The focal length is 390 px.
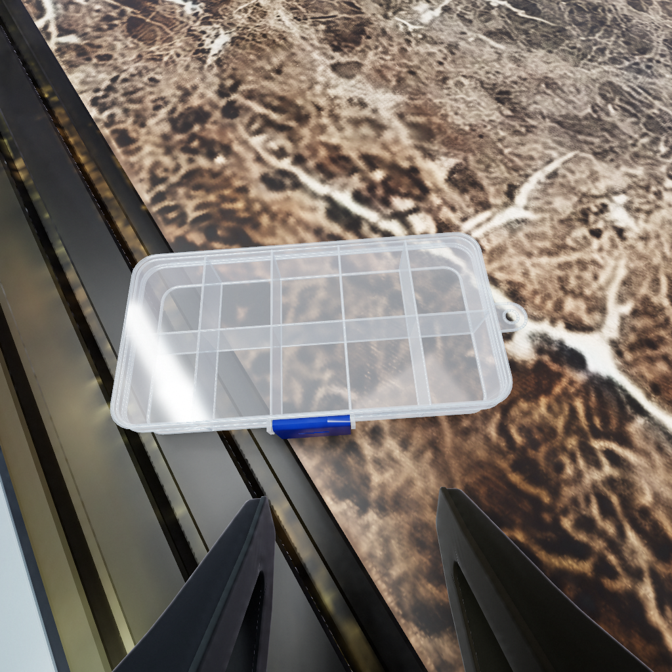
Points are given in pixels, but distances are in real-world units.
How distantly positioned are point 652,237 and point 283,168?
16.5 centimetres

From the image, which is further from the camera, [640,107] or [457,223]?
[640,107]

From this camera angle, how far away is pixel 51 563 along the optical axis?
0.128m

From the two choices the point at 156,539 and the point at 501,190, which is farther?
the point at 501,190

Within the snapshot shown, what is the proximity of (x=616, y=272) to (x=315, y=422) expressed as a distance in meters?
0.137

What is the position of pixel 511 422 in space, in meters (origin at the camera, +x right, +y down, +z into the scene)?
(0.062, 0.031, 0.139)

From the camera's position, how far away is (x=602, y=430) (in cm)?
13.7

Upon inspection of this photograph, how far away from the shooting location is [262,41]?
0.747 ft

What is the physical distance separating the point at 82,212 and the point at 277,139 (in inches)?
3.92

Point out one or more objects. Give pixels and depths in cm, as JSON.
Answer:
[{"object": "clear pill organizer box", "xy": [320, 332], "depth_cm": 13.1}]

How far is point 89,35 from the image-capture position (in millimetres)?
237

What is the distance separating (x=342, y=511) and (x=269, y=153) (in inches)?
6.50

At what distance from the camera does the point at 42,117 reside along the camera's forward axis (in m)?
0.210

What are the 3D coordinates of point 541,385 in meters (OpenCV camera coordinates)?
(0.075, 0.018, 0.144)

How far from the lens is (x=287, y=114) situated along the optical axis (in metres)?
0.204

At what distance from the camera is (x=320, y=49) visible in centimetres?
22.3

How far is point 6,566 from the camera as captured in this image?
12.5 centimetres

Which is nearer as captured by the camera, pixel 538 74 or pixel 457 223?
pixel 457 223
